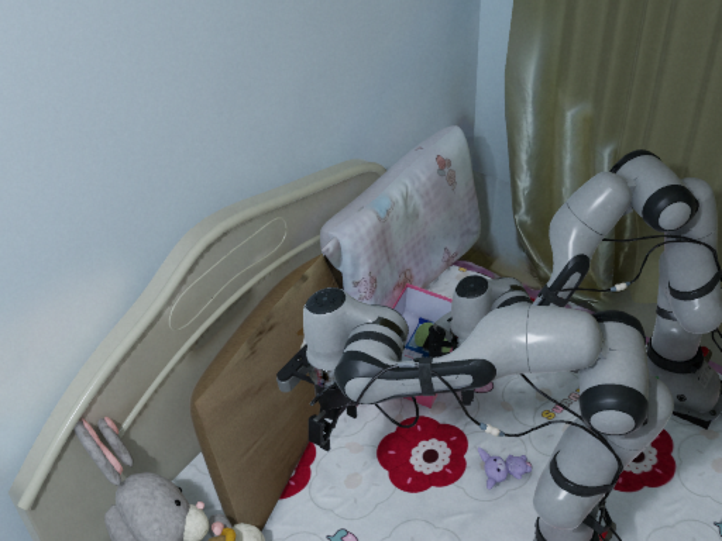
closer one? the point at (415,368) / the purple plush toy near (499,469)
the point at (415,368)
I need to know which is nearer the camera, the pale checked pillow near (399,241) or the grey plush rabbit near (176,520).
the grey plush rabbit
At what distance from the camera does the point at (656,196) appear?
approx. 174 cm
How far does the point at (697,207) lie from the point of view of this shot?
approx. 178 cm
When you look at this photo, can you tell me which of the two, the point at (598,498) or the point at (439,195), is positioned farther away from the camera that took it?
the point at (439,195)
